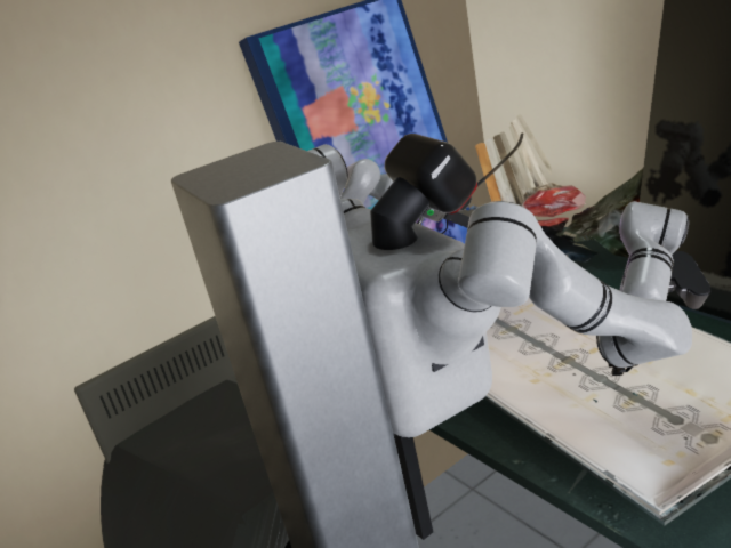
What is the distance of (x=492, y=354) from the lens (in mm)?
1529

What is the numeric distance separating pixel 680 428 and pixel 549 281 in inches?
20.69

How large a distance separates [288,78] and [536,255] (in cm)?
94.1

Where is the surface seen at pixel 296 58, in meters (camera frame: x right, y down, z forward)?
(-0.153, -0.476, 1.666)

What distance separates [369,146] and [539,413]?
775mm

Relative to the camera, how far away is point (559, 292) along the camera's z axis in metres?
0.884

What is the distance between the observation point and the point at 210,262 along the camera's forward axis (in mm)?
938

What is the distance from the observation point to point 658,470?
115.1 centimetres

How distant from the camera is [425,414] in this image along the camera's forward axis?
1.064 m

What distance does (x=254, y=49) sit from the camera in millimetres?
1613

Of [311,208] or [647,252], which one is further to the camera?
[647,252]

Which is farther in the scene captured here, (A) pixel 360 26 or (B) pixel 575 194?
(B) pixel 575 194

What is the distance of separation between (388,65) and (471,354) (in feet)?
3.127

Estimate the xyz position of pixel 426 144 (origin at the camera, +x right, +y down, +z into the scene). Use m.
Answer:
(0.084, -0.178, 1.035)

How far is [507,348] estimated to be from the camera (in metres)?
1.543

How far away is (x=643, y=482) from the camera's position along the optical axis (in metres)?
1.119

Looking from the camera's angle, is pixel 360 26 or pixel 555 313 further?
pixel 360 26
